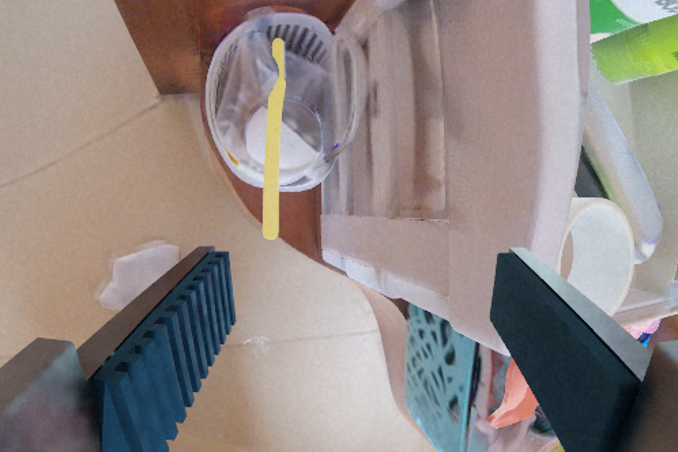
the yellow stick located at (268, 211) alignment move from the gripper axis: left by 5.9 cm, down by 2.7 cm
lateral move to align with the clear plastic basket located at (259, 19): left by 7.1 cm
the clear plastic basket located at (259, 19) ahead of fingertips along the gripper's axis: 22.5 cm
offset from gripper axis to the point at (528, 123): right by 4.8 cm, up by 3.5 cm
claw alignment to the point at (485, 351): right by 8.7 cm, down by 11.6 cm
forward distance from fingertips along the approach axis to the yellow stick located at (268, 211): 19.1 cm
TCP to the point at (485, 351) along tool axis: 15.9 cm
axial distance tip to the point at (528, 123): 3.7 cm
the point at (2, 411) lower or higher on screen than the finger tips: lower
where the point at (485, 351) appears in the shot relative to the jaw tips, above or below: below
